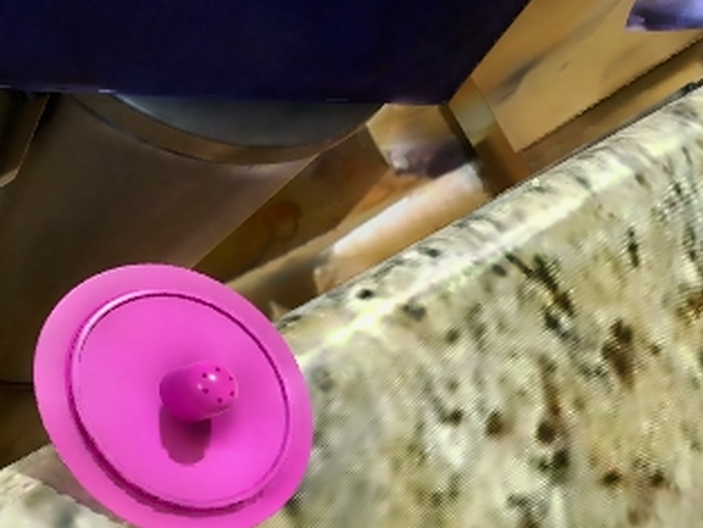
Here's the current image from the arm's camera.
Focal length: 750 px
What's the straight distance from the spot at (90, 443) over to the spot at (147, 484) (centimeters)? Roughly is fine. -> It's about 1 cm.
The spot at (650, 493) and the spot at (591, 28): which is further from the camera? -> The spot at (591, 28) is the more distant one.
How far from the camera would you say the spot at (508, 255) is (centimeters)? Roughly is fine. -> Close to 19 cm.
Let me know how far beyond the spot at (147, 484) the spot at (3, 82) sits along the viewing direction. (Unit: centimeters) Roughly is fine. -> Roughly 23 cm farther from the camera.
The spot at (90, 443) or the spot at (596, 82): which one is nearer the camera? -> The spot at (90, 443) is in front.
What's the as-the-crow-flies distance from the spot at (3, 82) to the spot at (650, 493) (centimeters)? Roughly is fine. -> Around 31 cm.
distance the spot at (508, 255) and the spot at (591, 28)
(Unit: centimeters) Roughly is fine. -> Approximately 119 cm.
